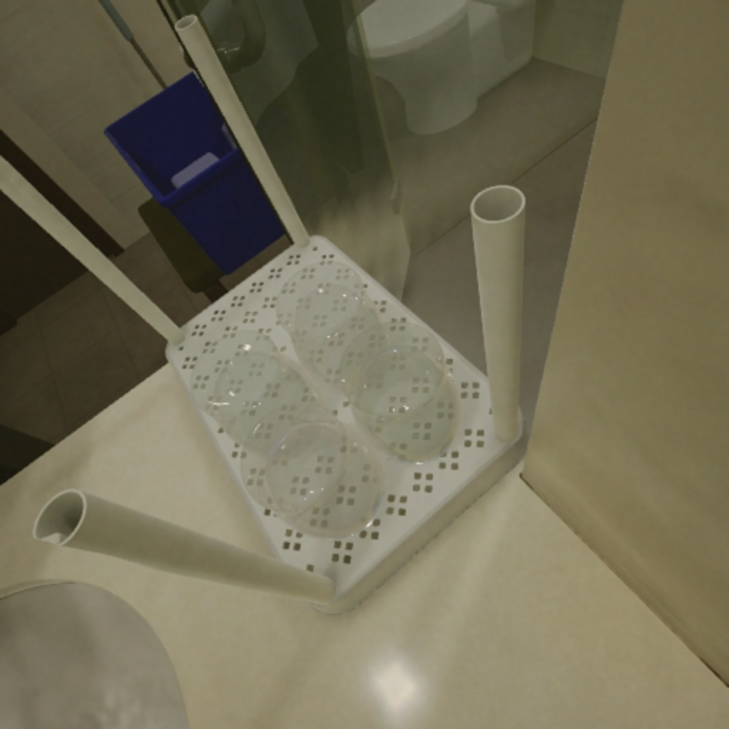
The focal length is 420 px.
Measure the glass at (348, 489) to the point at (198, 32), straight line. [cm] about 28.9 centimeters
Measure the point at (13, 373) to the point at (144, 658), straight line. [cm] about 179.5 centimeters
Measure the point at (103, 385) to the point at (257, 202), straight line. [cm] about 104.6 centimeters
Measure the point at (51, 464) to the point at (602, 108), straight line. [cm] about 51.7 centimeters
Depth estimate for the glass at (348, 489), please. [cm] about 22.9 centimeters
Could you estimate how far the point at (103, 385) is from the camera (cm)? about 155.2 centimeters
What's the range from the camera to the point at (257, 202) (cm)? about 93.1 centimeters
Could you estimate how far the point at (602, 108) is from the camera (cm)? about 8.0 centimeters
